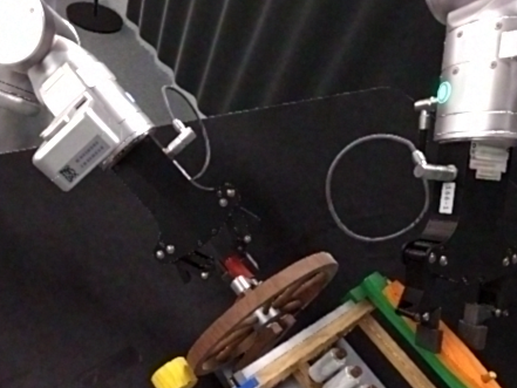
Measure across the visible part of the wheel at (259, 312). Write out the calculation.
Real size ≈ 12.5 cm
Edges: (188, 367), (332, 258)
Size in pixels = √((332 - 188)² + (367 - 258)²) = 181 px
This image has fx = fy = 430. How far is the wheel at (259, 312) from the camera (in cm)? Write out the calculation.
Depth = focal length × real size / size in pixels = 430 × 12.5 / 181 = 29.7 cm
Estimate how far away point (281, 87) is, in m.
1.434
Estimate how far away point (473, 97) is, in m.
0.278
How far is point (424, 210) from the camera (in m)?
0.346
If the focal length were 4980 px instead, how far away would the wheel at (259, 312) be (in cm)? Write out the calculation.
Depth = focal length × real size / size in pixels = 4980 × 12.5 / 181 = 343.9 cm
